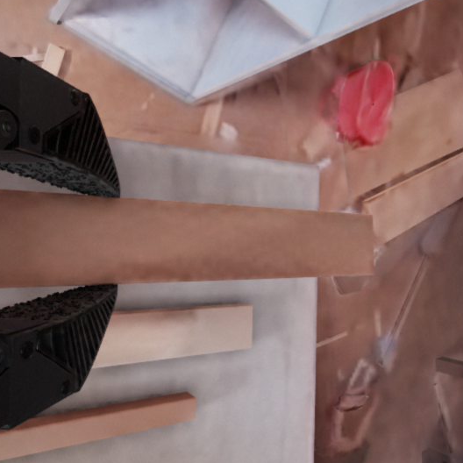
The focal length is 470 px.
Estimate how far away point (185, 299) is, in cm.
27.9
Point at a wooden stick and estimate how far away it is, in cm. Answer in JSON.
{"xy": [224, 327], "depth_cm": 28.1}
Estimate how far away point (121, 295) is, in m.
0.26
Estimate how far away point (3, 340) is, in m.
0.12
